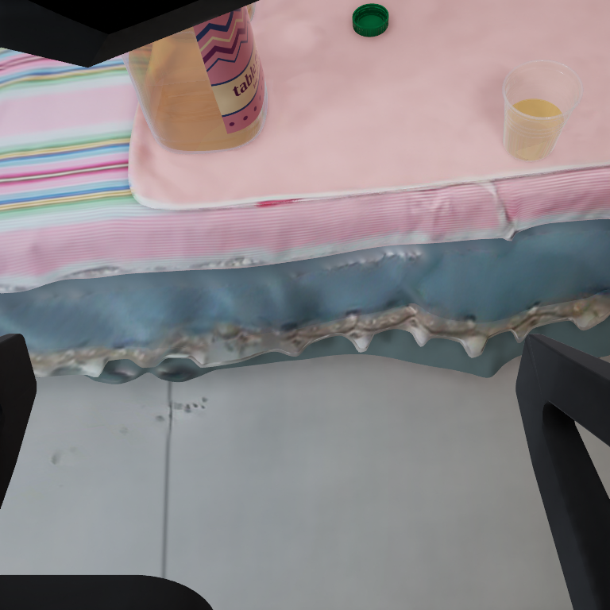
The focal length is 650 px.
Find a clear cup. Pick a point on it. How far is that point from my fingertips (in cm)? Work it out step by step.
Where the fingertips would meet: at (275, 360), depth ~ 13.1 cm
Clear cup: at (538, 130), depth ~ 56.3 cm
Forward = object depth - fingertip depth = 56.3 - 13.1 = 43.2 cm
Right of the fingertips ~ 21.0 cm
Down from the fingertips ~ -16.3 cm
Total distance = sqrt(forward**2 + right**2 + down**2) = sqrt(43.2**2 + 21.0**2 + (-16.3)**2) = 50.7 cm
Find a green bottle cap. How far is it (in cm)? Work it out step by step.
Position in the image: (369, 24)
Edge pixels: (352, 20), (388, 20)
Apparent size = 388 - 352 = 36 px
True size ~ 4.0 cm
Distance from the camera = focal length * true size / apparent size = 650 * 4.0 / 36 = 72.2 cm
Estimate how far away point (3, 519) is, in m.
0.973
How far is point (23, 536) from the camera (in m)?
0.958
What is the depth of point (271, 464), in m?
0.961
